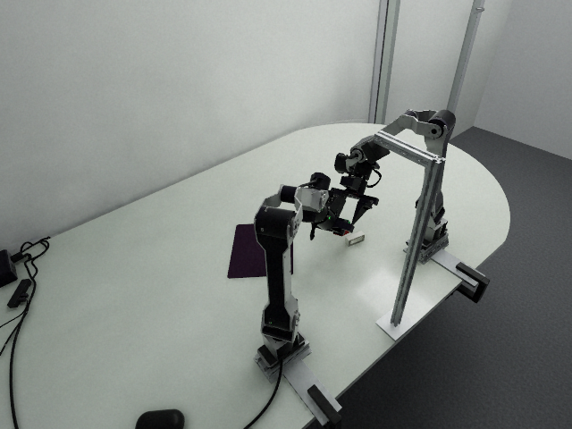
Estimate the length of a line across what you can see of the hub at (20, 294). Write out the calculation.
Real size ~ 9.8 cm
Edge pixels: (13, 307), (29, 279)
Size in the image = sqrt((29 - 13)**2 + (307 - 279)**2) = 32 px
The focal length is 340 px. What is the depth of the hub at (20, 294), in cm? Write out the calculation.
Distance = focal length * real size / size in the image = 340 * 9.8 / 32 = 104.1 cm
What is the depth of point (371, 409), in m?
1.455
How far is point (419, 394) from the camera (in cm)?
148.7
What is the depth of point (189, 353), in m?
0.911
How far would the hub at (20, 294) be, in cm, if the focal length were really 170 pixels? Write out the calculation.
Distance = focal length * real size / size in the image = 170 * 9.8 / 32 = 52.1 cm
